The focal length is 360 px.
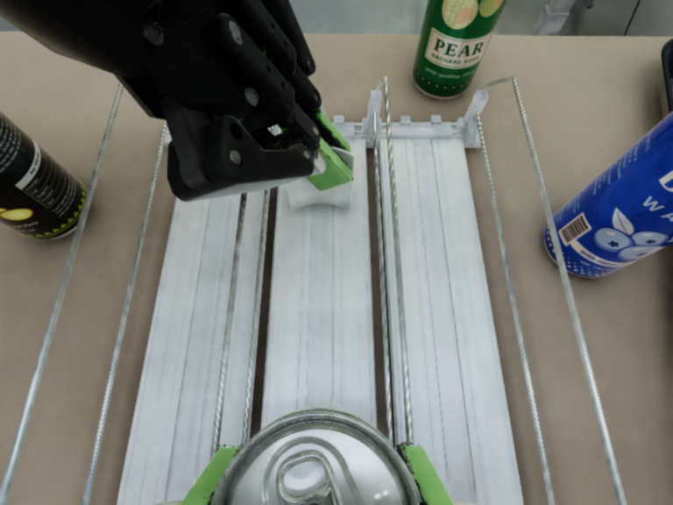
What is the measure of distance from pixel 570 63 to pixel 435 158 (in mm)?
177

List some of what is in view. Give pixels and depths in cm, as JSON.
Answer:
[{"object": "green soda can", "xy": [449, 30], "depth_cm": 25.3}]

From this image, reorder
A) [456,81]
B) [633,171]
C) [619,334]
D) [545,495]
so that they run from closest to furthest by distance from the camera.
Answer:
[633,171], [545,495], [619,334], [456,81]

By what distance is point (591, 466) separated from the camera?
20.5 centimetres

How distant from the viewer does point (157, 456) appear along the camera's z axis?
7.78 inches

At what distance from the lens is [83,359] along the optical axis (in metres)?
0.227

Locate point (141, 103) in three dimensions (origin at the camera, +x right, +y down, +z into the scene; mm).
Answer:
(-64, -49, 119)

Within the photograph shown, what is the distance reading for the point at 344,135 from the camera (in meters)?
0.279

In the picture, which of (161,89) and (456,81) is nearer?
(161,89)

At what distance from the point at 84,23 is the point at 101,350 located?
0.198m

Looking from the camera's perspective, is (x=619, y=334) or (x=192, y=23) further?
(x=619, y=334)

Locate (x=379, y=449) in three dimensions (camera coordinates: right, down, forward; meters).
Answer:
(0.011, 0.051, 0.094)

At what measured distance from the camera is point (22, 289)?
24.4cm

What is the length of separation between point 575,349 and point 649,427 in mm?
55

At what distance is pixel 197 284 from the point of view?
0.236 meters

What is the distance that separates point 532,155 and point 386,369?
0.136m

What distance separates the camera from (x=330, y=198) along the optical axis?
9.88 inches

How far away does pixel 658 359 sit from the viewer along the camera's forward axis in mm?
228
